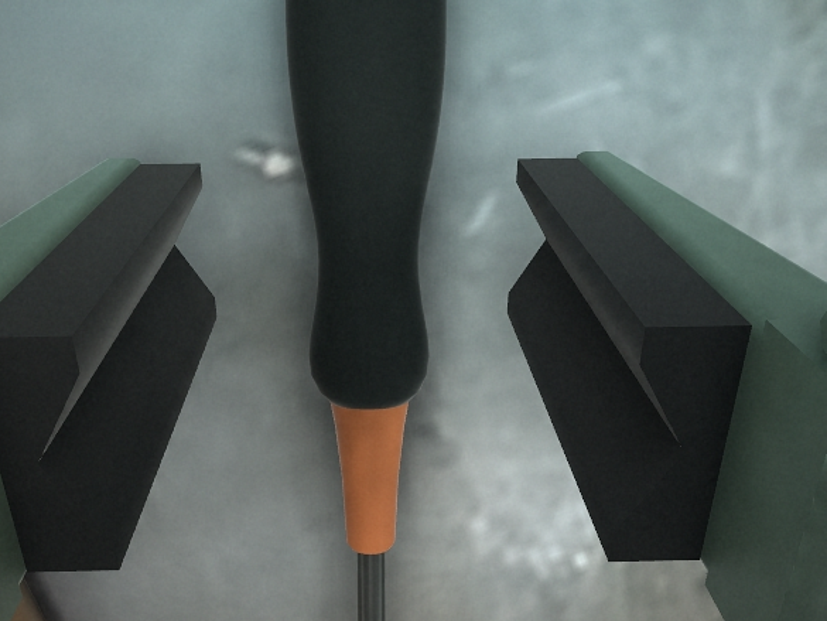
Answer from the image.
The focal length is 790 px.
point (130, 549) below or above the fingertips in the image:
below
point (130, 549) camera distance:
141 millimetres
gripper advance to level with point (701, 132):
36 millimetres
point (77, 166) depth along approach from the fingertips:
34 millimetres
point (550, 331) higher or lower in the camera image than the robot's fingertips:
lower
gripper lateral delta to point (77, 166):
left by 48 millimetres
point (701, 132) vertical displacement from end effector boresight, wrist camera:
up by 6 millimetres
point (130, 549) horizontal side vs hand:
left
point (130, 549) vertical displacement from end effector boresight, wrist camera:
down by 62 millimetres
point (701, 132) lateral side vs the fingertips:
right
